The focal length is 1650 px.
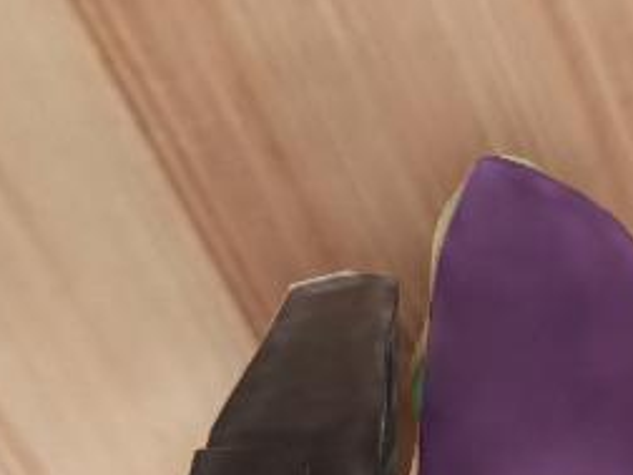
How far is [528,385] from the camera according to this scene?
0.163 metres

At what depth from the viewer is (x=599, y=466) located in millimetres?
167

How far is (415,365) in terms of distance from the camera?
0.550 feet

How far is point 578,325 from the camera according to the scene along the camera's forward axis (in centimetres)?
16.0

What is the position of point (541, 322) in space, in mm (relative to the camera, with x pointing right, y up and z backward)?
(22, -8, -160)

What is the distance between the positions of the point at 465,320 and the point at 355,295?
1.1cm

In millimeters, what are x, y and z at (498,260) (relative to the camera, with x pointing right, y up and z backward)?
(17, -2, -157)

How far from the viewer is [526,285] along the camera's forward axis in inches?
6.24

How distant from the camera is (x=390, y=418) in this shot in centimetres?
14.1

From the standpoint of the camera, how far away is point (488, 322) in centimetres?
16.0

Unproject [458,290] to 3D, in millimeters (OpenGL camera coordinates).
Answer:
(14, -5, -159)

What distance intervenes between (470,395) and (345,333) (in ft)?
0.059

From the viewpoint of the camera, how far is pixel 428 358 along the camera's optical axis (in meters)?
0.163

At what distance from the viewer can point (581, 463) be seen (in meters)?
0.167

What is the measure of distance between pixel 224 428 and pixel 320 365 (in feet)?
0.044
